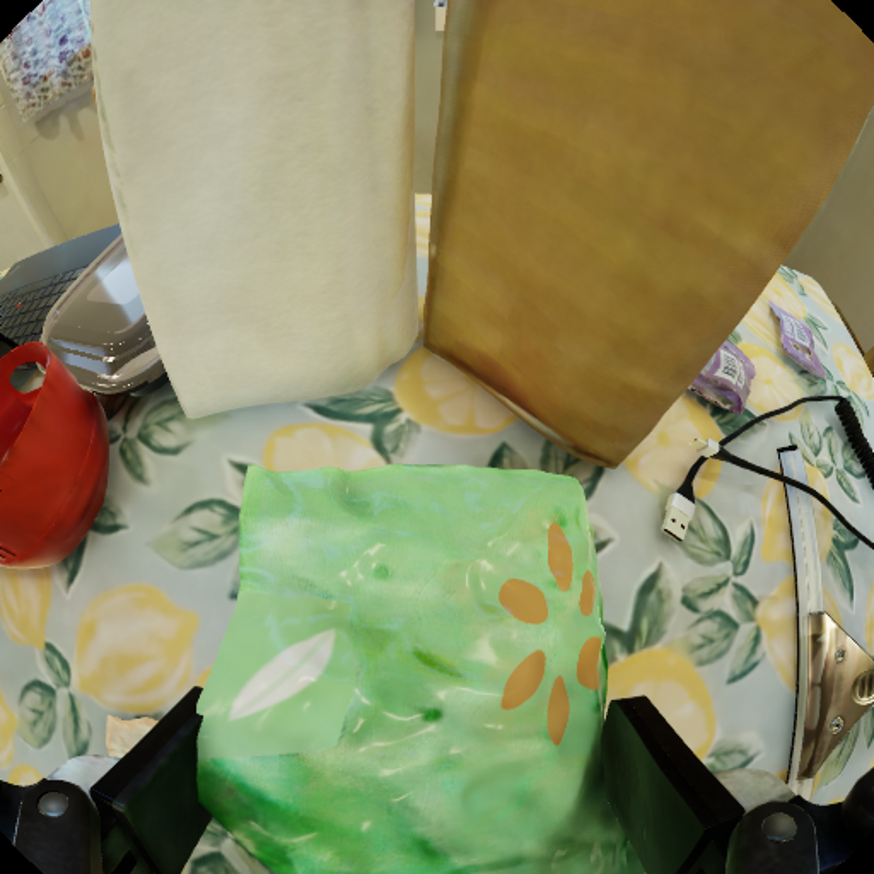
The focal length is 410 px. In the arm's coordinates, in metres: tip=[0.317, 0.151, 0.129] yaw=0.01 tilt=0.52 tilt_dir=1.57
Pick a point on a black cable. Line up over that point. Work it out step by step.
Black cable: pixel (676, 521)
Going straight down, the gripper lands at: (426, 689)
Gap right in the image ~ 0.117 m
Gap up in the image ~ 0.065 m
Image right, in the arm's axes = (cos(yaw), sin(yaw)) = (cos(0.01), sin(0.01)) = (1.000, 0.010)
Image up, in the arm's axes = (-sin(yaw), cos(yaw)) = (-0.010, 1.000)
Move = gap right * image right + gap up * image up = 0.117 * (1.000, 0.010) + 0.065 * (-0.010, 1.000) = (0.116, 0.066) m
New position = tip + move = (0.317, 0.151) + (0.116, 0.066) = (0.433, 0.217) m
Length of the move = sqrt(0.116**2 + 0.066**2) = 0.133 m
Lined up already (within 0.02 m)? 0.133 >= 0.02, so no
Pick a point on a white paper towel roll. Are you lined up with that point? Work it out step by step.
White paper towel roll: pixel (292, 190)
Going straight down, the gripper lands at: (426, 689)
Gap right in the image ~ -0.040 m
Gap up in the image ~ 0.131 m
Image right, in the arm's axes = (cos(yaw), sin(yaw)) = (cos(0.01), sin(0.01)) = (1.000, 0.010)
Image up, in the arm's axes = (-sin(yaw), cos(yaw)) = (-0.010, 1.000)
Move = gap right * image right + gap up * image up = -0.040 * (1.000, 0.010) + 0.131 * (-0.010, 1.000) = (-0.041, 0.131) m
New position = tip + move = (0.317, 0.151) + (-0.041, 0.131) = (0.276, 0.282) m
Length of the move = sqrt((-0.041)**2 + 0.131**2) = 0.137 m
Lined up (within 0.02 m)? 0.137 >= 0.02, so no
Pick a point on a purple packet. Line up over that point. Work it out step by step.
Purple packet: pixel (799, 347)
Going straight down, the gripper lands at: (426, 689)
Gap right in the image ~ 0.290 m
Gap up in the image ~ 0.190 m
Image right, in the arm's axes = (cos(yaw), sin(yaw)) = (cos(0.01), sin(0.01)) = (1.000, 0.010)
Image up, in the arm's axes = (-sin(yaw), cos(yaw)) = (-0.010, 1.000)
Move = gap right * image right + gap up * image up = 0.290 * (1.000, 0.010) + 0.190 * (-0.010, 1.000) = (0.288, 0.193) m
New position = tip + move = (0.317, 0.151) + (0.288, 0.193) = (0.605, 0.344) m
Length of the move = sqrt(0.288**2 + 0.193**2) = 0.347 m
Lined up already (within 0.02 m)? 0.347 >= 0.02, so no
